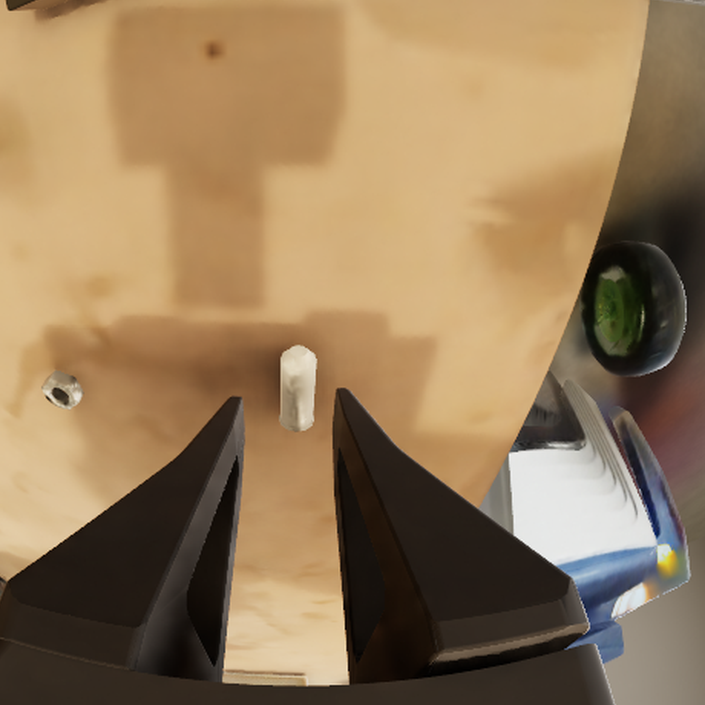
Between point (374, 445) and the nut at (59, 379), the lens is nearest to point (374, 445).
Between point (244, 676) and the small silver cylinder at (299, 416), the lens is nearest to the small silver cylinder at (299, 416).
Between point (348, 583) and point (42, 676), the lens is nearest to point (42, 676).
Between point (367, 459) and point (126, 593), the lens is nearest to point (126, 593).
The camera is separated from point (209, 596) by 9 cm.
